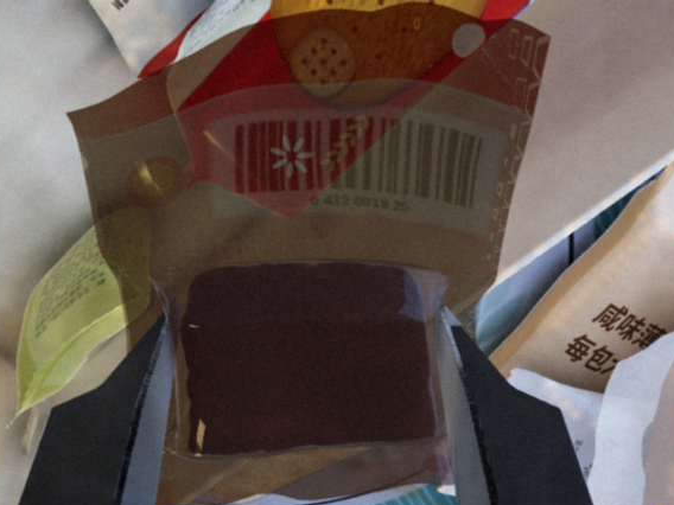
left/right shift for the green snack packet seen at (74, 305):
left by 60 mm
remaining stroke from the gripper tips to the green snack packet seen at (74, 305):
58 mm
